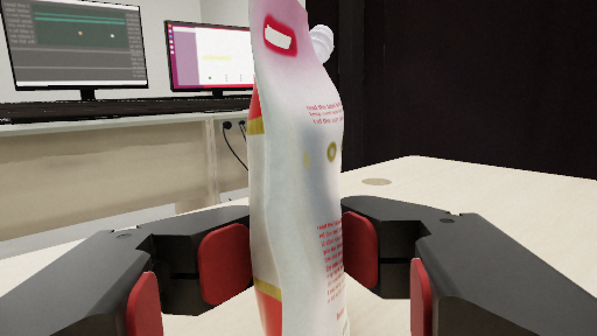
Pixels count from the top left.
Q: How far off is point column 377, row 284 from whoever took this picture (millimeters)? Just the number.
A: 165
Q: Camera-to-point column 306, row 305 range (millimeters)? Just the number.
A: 160
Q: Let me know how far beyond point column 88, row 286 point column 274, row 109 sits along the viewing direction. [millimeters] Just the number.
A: 37
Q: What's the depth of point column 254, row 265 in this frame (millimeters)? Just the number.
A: 171
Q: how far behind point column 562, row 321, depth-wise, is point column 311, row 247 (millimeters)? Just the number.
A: 82
